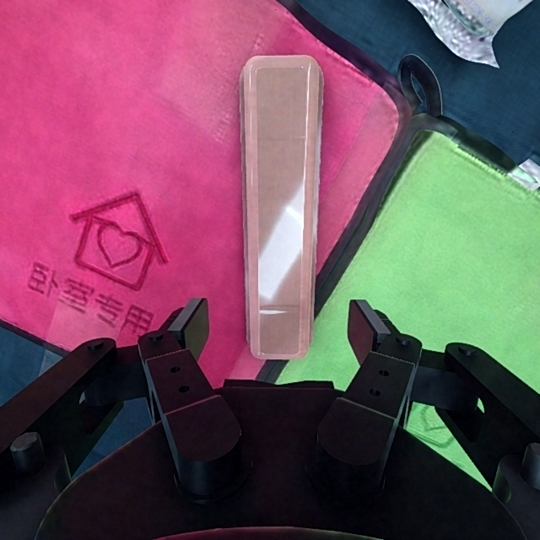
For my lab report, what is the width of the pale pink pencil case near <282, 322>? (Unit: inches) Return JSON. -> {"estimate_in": 2.0}
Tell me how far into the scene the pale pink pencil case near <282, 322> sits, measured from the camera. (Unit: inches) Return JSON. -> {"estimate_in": 8.3}
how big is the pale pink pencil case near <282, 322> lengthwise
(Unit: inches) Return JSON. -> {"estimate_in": 7.4}
